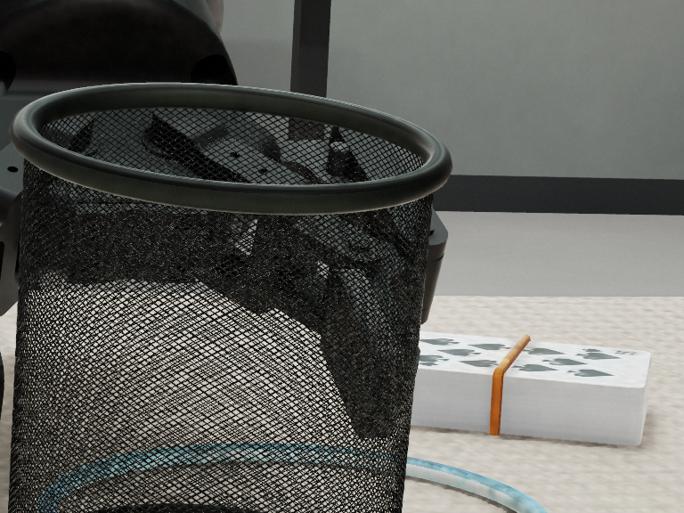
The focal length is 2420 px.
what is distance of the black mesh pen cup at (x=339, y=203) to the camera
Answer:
17.8 inches.
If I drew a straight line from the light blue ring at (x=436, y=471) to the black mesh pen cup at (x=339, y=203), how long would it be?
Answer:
8.7 inches.
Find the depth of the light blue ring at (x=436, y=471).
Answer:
26.0 inches.
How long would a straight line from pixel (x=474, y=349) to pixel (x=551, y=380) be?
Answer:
1.7 inches.
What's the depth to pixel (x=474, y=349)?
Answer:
29.6 inches.
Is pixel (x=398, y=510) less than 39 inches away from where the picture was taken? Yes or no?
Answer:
Yes.
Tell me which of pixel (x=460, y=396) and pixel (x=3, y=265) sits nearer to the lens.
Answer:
Pixel (x=3, y=265).
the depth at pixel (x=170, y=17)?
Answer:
23.5 inches.
